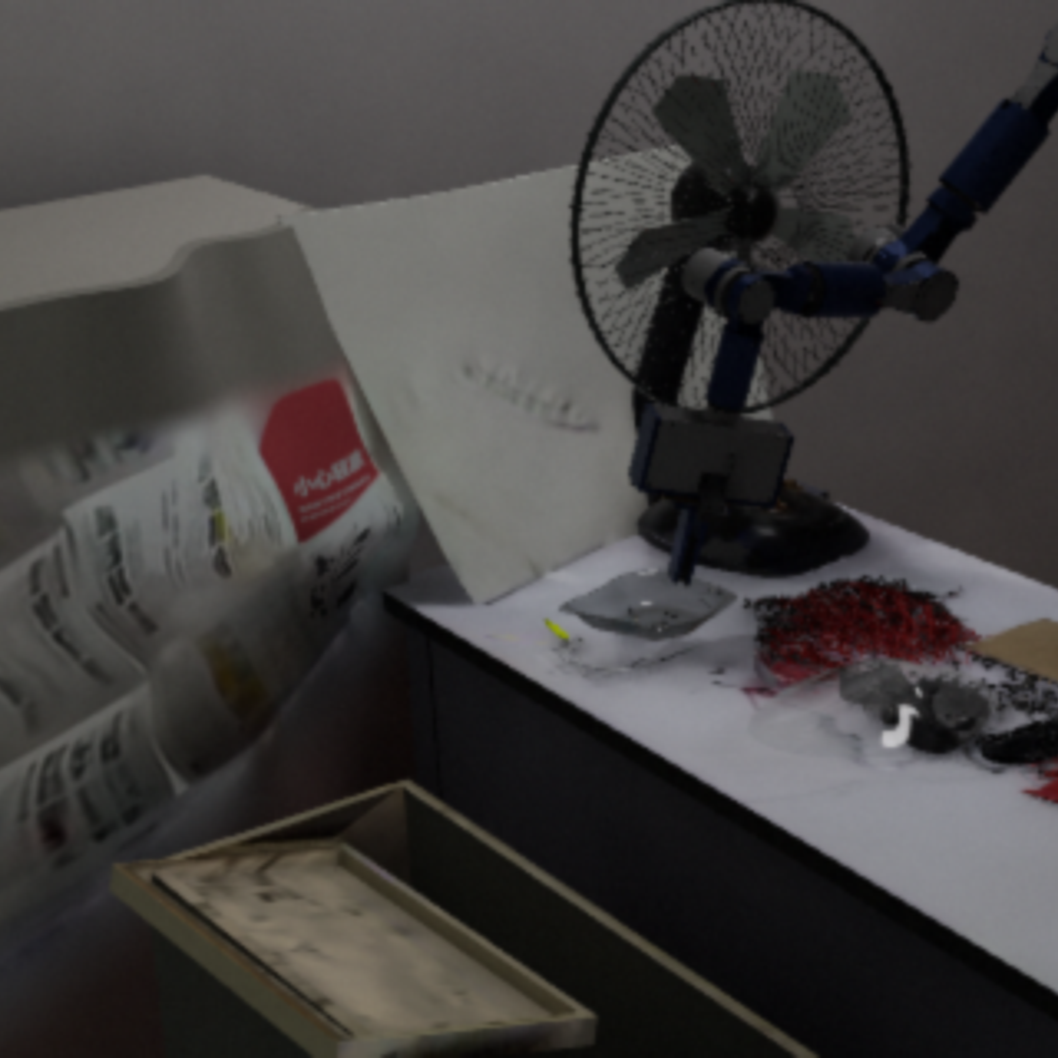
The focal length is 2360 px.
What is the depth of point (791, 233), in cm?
270.8
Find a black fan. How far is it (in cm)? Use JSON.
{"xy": [709, 206], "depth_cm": 266.8}
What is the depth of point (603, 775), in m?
2.42
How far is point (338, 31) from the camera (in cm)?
302.2
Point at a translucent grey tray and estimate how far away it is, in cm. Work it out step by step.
Location: (682, 603)
Edges: (558, 606), (727, 606)
Apparent size = 727 - 558 = 169 px
Real size: about 18.3 cm
Distance from the camera = focal length * real size / apparent size = 2360 * 18.3 / 169 = 255.6 cm
